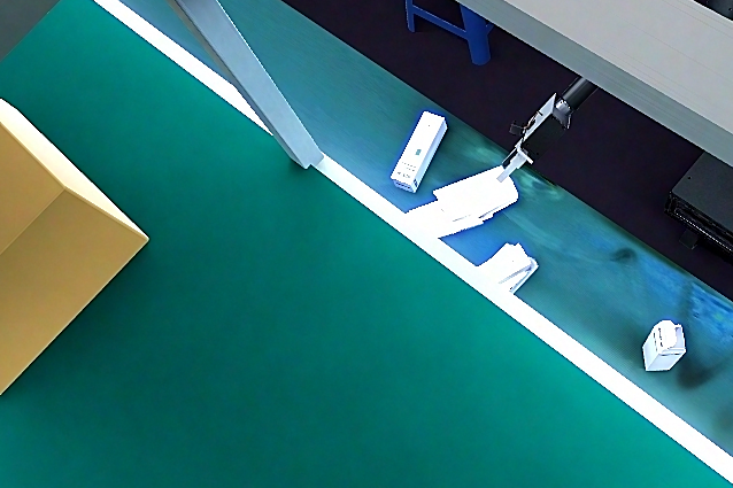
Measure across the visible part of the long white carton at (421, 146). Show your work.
Actual size ≈ 18.2 cm
Edges: (401, 188), (437, 115)
Size in the image = sqrt((437 - 401)^2 + (188 - 115)^2) = 81 px
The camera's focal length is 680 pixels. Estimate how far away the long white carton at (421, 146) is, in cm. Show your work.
Distance from the camera = focal length * actual size / size in the image = 680 * 18.2 / 81 = 152.8 cm
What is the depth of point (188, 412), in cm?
100.6
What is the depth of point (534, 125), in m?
1.295
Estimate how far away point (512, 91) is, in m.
2.392
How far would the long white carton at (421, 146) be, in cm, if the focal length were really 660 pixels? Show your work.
Distance from the camera = focal length * actual size / size in the image = 660 * 18.2 / 81 = 148.3 cm
